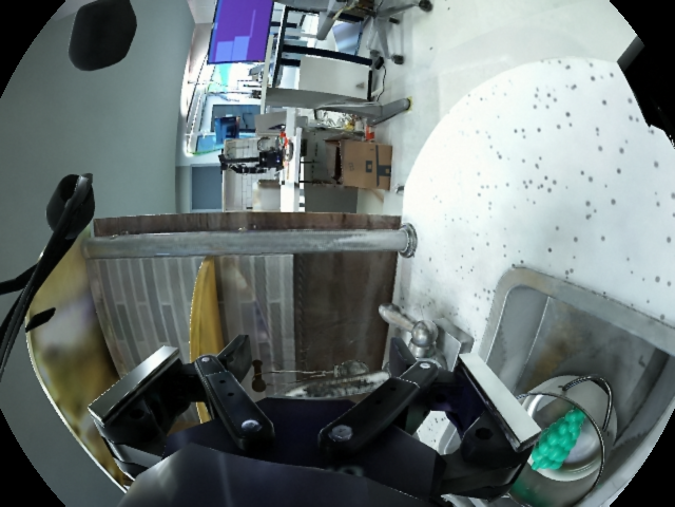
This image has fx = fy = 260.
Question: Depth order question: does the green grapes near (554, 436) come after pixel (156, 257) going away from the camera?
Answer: no

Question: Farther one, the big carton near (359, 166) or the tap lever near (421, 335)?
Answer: the big carton

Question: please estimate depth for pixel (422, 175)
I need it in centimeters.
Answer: about 28.6 centimeters

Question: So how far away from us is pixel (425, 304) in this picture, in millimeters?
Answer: about 287 millimeters

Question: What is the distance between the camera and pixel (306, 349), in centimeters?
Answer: about 34.1 centimeters

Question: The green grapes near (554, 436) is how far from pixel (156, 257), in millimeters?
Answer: about 431 millimeters

